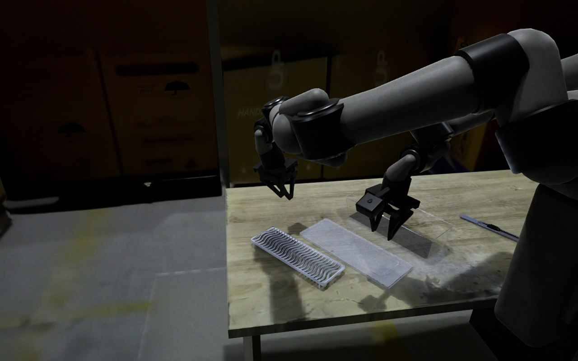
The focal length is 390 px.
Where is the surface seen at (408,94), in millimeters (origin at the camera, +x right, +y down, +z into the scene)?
(150, -109, 489)

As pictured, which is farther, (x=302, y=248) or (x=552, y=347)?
(x=552, y=347)

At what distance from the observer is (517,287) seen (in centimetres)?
64.2

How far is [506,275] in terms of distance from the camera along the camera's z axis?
0.666m

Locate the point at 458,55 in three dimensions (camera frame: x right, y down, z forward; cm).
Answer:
(21.7, -16.0, 49.7)

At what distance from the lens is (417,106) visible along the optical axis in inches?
19.21

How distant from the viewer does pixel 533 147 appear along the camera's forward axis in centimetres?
45.5

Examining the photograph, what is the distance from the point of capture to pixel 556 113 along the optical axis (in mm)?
443

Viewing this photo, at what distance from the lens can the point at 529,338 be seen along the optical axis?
2.098 ft

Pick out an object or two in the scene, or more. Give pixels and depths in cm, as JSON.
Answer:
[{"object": "translucent plastic lid", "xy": [341, 243], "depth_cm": 101.1}, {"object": "silver box cutter", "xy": [485, 224], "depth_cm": 109.9}, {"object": "white wavy tray", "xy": [305, 273], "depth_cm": 89.3}]

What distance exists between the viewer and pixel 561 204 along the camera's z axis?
1.805 feet

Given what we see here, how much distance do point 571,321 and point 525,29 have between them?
44.2 cm

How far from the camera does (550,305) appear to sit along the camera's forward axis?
1.965ft

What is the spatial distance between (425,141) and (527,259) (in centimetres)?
25.6

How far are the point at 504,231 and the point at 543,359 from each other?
63.7 centimetres

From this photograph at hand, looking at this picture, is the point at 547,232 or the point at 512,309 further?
the point at 512,309

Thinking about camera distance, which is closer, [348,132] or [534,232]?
[348,132]

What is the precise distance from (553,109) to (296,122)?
305 millimetres
